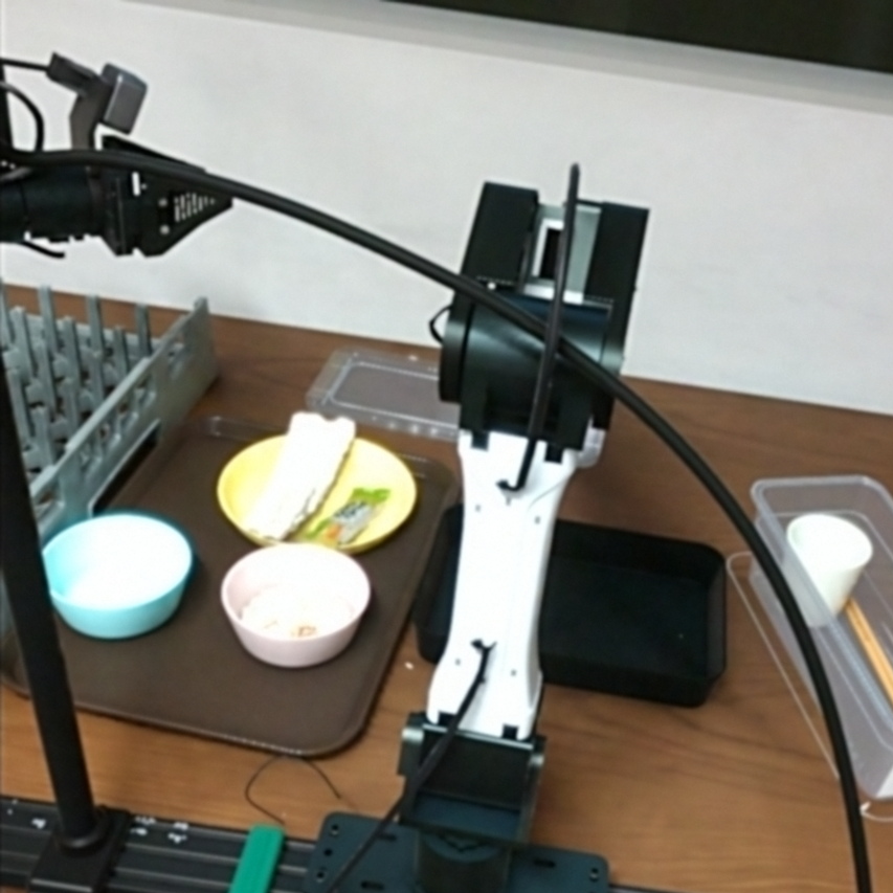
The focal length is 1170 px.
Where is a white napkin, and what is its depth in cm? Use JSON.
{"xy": [273, 514], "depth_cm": 106.5}
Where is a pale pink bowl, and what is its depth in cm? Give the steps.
Location: (282, 562)
Edges: (225, 605), (365, 605)
Apparent size = 365 - 225 = 140 px
Real size: about 11.5 cm
Depth = focal length * real size / apparent size = 1170 * 11.5 / 140 = 96.1 cm
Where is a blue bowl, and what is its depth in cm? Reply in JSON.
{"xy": [143, 570], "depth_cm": 103.5}
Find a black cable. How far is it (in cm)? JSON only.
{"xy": [854, 805], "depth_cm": 60.2}
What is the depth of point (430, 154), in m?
1.274
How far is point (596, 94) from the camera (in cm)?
122.0
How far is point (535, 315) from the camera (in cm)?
58.7
